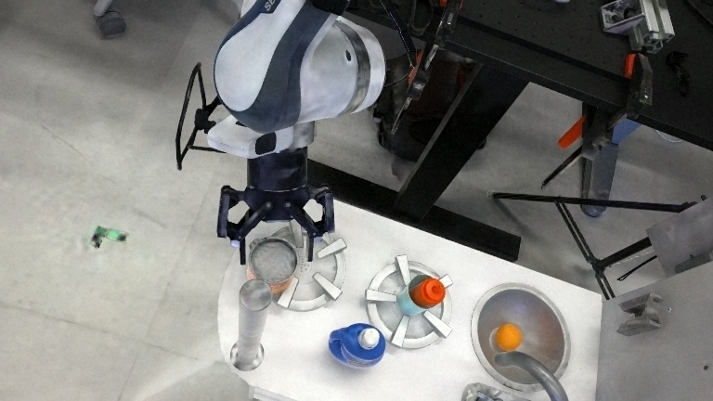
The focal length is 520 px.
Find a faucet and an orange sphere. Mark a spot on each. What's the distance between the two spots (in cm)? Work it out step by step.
Faucet: pixel (554, 385), depth ≈ 60.3 cm
Orange sphere: pixel (503, 336), depth ≈ 82.0 cm
Gap in the image plane ≈ 0.2 cm
Depth gap = 82.0 − 60.3 = 21.7 cm
Distance = √(gap in the image plane² + depth gap²) = √(0.2² + 21.7²) = 21.7 cm
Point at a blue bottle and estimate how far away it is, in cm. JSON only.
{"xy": [361, 358], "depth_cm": 65.0}
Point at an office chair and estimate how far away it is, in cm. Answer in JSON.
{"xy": [103, 11], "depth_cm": 131.8}
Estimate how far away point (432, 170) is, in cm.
109.4
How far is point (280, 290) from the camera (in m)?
0.709
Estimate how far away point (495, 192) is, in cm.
139.2
